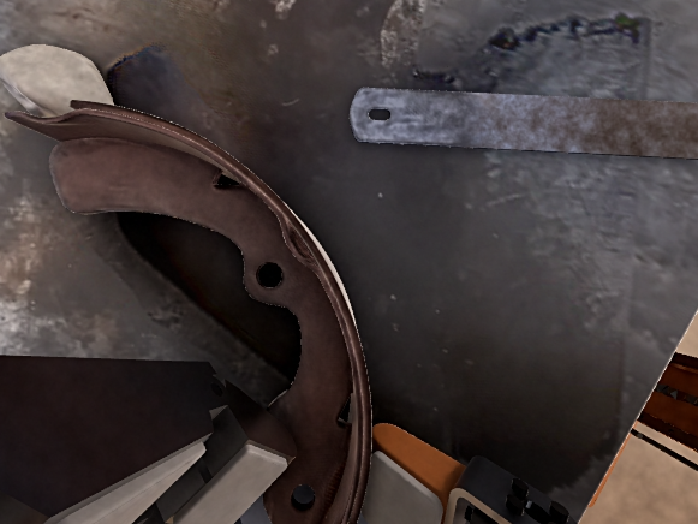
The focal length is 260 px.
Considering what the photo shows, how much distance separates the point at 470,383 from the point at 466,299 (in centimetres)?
4.0

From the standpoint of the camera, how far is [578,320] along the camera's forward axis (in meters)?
0.129

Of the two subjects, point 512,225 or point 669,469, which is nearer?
point 512,225

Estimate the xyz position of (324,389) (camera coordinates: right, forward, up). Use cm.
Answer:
(-1.0, 10.4, -5.1)

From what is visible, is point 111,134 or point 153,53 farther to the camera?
point 153,53

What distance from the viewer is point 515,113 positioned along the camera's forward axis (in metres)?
0.127

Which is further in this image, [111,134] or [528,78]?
[528,78]

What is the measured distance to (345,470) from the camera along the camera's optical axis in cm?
10.1

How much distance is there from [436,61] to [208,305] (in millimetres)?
165

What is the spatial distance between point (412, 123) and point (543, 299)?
106 mm

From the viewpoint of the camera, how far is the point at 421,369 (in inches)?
4.98

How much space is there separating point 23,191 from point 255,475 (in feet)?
0.571

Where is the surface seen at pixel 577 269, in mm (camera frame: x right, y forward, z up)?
(108, 130, -4)

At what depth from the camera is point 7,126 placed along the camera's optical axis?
0.121 meters

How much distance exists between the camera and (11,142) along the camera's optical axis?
121 millimetres

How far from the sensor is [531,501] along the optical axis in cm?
7.4

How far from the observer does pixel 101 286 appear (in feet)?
0.399
